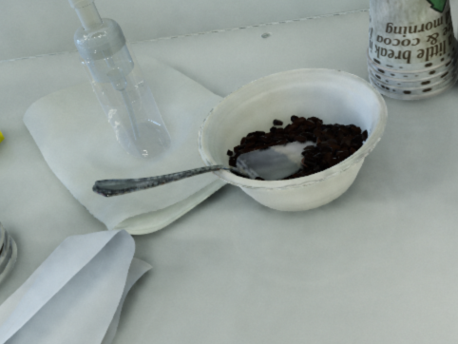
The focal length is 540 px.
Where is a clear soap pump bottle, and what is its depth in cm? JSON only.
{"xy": [133, 90], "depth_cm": 50.0}
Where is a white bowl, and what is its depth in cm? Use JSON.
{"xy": [344, 94], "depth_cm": 47.6}
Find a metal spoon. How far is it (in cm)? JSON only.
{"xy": [285, 154], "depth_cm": 45.5}
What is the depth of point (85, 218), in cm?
48.4
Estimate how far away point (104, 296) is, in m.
0.380
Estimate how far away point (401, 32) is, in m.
0.491
